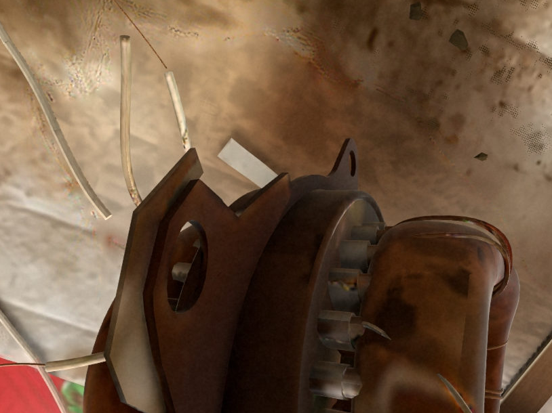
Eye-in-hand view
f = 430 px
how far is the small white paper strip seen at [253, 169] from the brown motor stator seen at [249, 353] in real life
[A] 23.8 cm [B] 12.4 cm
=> B
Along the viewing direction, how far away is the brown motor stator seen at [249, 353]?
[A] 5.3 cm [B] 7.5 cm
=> B
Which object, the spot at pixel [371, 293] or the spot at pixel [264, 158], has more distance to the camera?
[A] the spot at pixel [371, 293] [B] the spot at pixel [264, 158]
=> B
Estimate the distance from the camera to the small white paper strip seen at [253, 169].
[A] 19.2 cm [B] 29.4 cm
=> A
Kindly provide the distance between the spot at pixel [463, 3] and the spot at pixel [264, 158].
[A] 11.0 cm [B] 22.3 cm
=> A
